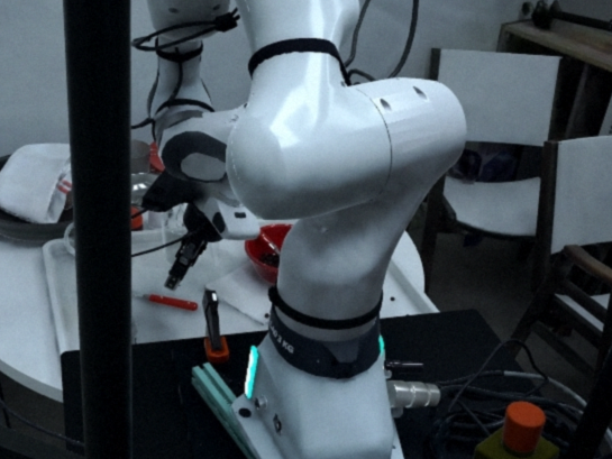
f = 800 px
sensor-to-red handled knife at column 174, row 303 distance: 5 feet
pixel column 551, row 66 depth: 9 feet
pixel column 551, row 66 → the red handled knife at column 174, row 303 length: 6 feet
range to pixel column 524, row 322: 7 feet
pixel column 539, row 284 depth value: 7 feet
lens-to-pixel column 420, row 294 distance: 5 feet
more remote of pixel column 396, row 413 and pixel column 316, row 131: pixel column 396, row 413
